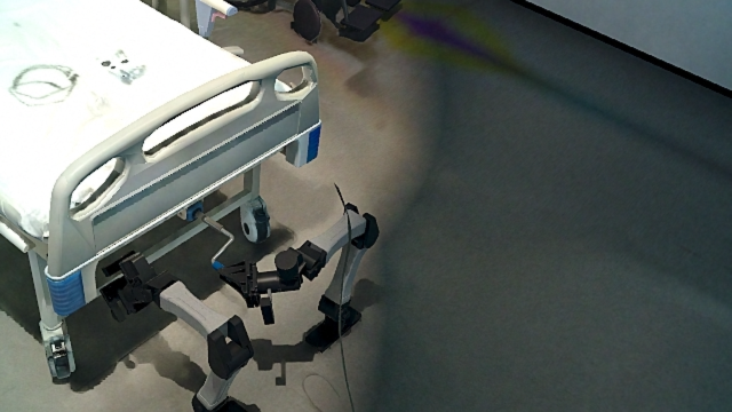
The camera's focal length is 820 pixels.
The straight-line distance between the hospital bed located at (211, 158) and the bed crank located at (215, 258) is 0.9 ft.
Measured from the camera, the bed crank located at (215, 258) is 7.1 ft away.
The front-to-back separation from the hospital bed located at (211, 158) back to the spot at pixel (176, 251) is 2.0 ft.
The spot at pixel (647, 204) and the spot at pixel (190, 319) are 6.6 ft apart.
